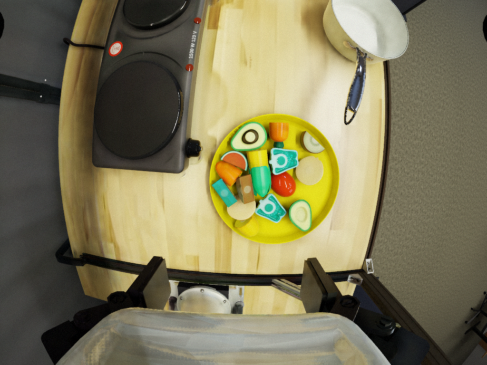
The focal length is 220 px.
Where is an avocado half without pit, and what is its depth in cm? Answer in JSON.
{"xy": [301, 218], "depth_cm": 40.7}
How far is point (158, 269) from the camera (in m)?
0.115
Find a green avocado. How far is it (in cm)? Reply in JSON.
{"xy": [255, 136], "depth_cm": 36.9}
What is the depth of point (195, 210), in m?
0.426
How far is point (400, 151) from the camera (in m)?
1.180
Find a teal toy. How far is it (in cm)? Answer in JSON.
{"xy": [269, 204], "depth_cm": 40.3}
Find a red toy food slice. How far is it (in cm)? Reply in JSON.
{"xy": [234, 160], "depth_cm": 38.3}
